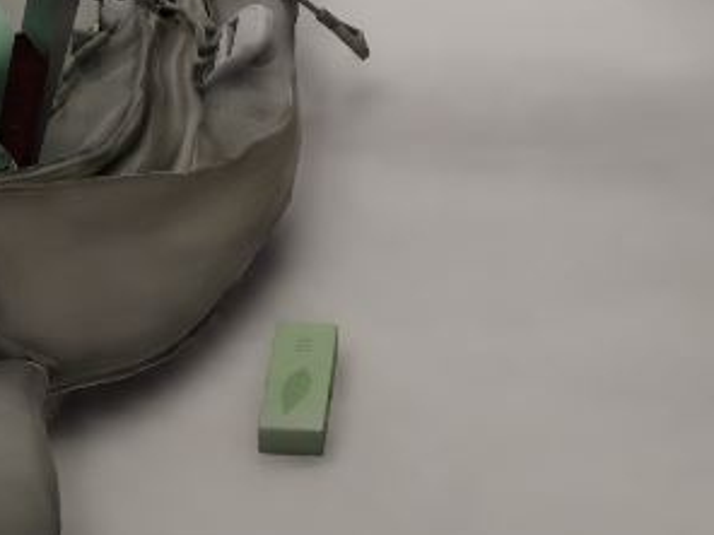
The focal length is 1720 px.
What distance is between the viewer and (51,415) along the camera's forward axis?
0.551 m

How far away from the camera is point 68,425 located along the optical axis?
0.552m

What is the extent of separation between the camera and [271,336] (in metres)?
0.589

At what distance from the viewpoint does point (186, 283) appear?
55.6cm

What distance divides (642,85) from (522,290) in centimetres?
16.3

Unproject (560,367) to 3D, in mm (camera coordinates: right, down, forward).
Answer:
(68, 34, 575)

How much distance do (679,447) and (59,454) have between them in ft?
0.638

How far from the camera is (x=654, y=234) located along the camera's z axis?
2.098 ft

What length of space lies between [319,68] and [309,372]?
0.223 m

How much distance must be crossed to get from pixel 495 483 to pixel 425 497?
23 mm

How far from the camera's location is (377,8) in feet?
2.593

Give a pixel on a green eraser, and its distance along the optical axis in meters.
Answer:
[297, 360], 0.560 meters

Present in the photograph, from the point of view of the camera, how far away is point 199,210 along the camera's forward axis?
1.858ft

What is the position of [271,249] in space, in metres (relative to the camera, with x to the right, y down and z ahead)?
(-0.031, -0.007, 0.632)

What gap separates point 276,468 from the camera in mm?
535
